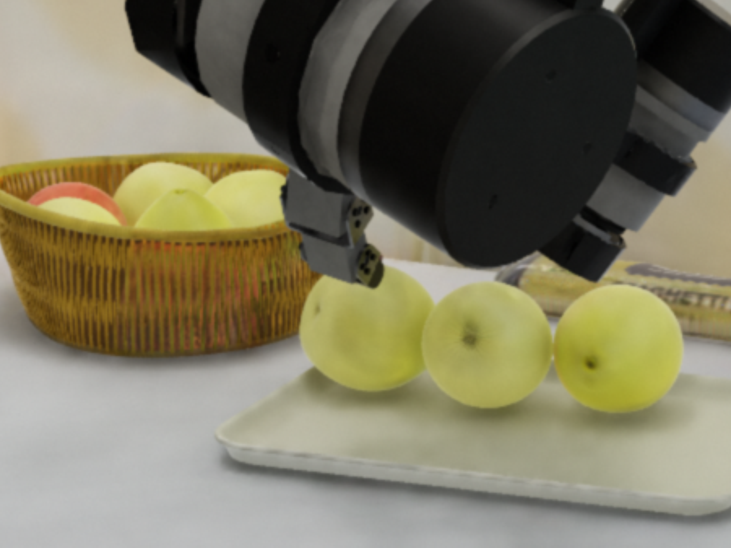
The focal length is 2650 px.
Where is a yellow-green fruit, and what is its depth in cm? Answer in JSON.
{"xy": [509, 337], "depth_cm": 149.1}
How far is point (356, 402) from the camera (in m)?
1.540
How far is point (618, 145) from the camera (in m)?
0.914
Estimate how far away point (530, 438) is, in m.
1.477
